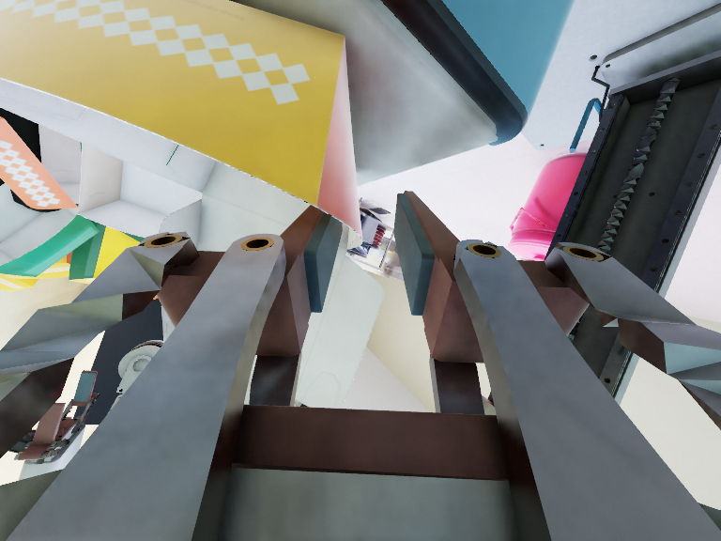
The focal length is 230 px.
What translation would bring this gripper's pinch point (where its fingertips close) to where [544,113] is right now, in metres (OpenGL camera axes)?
(0.433, 0.348, -0.449)

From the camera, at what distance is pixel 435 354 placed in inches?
2.14

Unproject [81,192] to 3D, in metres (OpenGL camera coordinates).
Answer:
(-0.290, 0.081, -0.243)

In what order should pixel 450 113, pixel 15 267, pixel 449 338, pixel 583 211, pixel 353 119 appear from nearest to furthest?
pixel 449 338
pixel 450 113
pixel 353 119
pixel 15 267
pixel 583 211

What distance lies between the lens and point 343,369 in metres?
0.152

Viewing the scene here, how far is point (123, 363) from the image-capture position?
43.7cm

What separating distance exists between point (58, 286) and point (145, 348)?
1.032 m

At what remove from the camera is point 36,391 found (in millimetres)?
22

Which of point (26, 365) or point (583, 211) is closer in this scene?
point (26, 365)

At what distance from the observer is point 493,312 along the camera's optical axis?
0.030 metres

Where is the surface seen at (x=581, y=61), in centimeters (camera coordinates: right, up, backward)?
(40.6, 38.3, -43.0)

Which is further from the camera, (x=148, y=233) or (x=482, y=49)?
(x=148, y=233)

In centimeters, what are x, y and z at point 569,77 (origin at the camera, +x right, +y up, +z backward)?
(41.3, 38.1, -46.3)

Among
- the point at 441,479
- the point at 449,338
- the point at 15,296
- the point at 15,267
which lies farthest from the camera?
the point at 15,296

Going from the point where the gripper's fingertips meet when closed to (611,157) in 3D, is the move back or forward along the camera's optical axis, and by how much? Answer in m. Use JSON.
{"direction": "forward", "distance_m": 0.309}

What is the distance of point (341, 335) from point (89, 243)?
0.477m

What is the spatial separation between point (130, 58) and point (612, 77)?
696mm

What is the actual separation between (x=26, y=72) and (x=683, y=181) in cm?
57.0

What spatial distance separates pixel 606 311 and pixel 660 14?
0.627 meters

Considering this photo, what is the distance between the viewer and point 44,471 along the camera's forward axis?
1.260 feet

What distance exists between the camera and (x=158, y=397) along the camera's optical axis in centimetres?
2.0

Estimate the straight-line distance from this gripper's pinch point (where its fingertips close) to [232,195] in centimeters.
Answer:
10.5

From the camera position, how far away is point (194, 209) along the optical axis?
6.19 inches

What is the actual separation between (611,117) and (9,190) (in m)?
0.917

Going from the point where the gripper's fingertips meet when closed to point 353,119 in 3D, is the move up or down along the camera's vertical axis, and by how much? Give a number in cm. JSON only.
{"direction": "up", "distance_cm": 3.4}

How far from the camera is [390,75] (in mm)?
67

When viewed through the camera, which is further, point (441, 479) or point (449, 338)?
point (449, 338)
